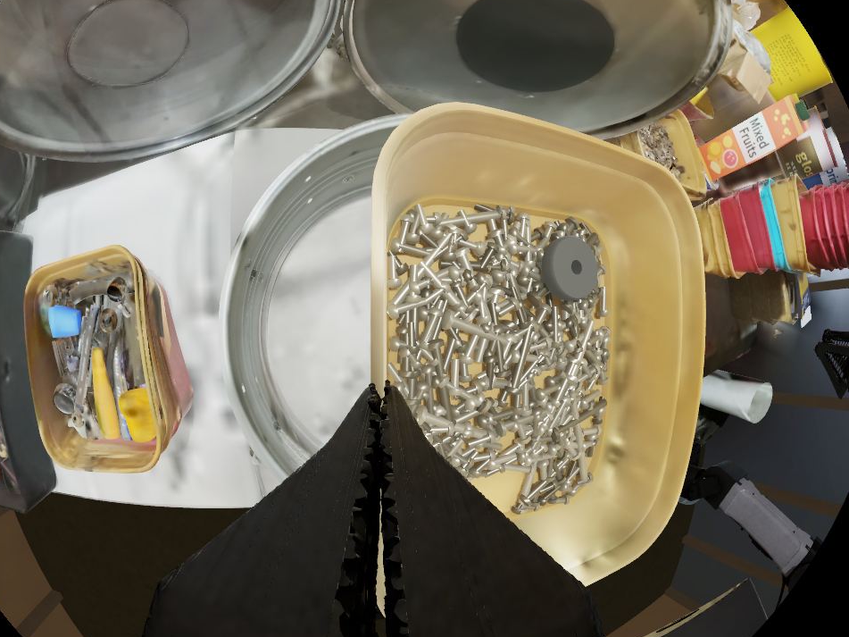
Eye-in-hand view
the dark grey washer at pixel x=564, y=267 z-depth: 142 millimetres.
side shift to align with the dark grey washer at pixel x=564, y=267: 82 millimetres to the right.
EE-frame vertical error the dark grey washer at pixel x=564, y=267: 17 millimetres up.
